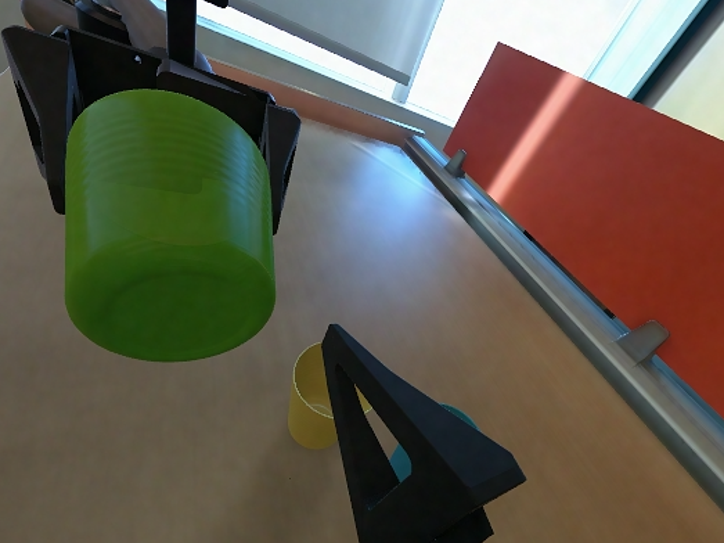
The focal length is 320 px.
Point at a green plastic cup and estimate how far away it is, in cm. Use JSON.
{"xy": [198, 189], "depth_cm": 10.3}
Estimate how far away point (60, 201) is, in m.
0.12
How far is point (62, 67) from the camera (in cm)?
13.5
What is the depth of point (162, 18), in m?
0.21
